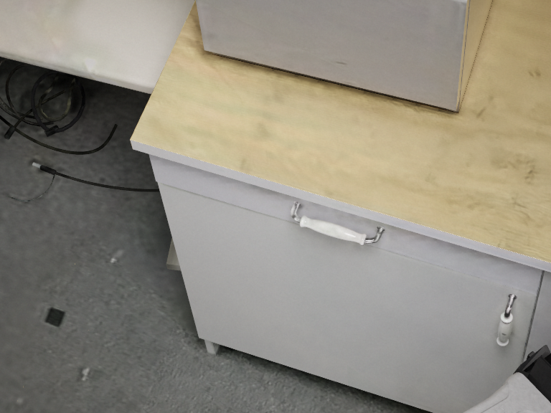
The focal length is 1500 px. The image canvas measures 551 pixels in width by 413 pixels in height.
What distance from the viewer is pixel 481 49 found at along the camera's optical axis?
222.7 cm

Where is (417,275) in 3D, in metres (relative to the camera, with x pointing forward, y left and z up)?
(2.298, -0.218, -0.106)

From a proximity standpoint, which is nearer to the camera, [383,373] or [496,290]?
[496,290]

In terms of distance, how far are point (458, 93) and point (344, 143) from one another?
0.596 feet

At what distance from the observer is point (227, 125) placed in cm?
219.0

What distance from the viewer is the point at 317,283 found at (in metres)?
2.462

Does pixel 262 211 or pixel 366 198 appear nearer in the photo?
pixel 366 198

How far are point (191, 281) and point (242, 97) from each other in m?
0.537

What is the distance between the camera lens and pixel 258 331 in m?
2.750

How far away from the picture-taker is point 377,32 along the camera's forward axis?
2.016 meters

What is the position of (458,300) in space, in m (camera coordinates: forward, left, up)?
(2.323, -0.283, -0.145)

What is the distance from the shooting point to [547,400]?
5.564ft

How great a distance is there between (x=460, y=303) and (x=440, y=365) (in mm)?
278

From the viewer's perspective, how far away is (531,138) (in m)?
2.151

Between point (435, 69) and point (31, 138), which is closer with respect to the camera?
point (435, 69)

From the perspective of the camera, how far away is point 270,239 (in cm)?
237.6

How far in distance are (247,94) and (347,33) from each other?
0.764 feet

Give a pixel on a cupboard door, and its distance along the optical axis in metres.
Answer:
[420,305], 2.391 metres
